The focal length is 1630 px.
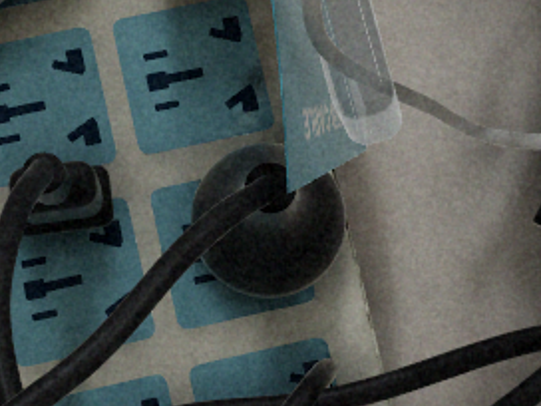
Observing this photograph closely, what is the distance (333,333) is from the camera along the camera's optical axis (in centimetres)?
39.5

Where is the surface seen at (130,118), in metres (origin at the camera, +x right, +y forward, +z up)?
(-0.034, 0.404, 0.021)

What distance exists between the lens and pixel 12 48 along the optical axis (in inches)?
15.96

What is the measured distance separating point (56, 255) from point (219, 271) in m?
0.041

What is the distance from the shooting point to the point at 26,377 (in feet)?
1.288

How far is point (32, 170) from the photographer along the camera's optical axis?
1.151ft

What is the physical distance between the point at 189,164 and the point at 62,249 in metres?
0.037

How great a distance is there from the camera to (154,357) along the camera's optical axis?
0.394 m

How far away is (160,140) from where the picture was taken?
402 mm

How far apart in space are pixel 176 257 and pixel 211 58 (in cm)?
9.4

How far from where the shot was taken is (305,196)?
0.372 meters

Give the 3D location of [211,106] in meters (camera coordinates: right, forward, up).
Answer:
(-0.014, 0.404, 0.024)

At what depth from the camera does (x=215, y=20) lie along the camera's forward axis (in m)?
0.408

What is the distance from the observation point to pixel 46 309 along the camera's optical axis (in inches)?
15.53

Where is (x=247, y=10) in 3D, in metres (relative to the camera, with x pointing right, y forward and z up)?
(-0.006, 0.408, 0.048)
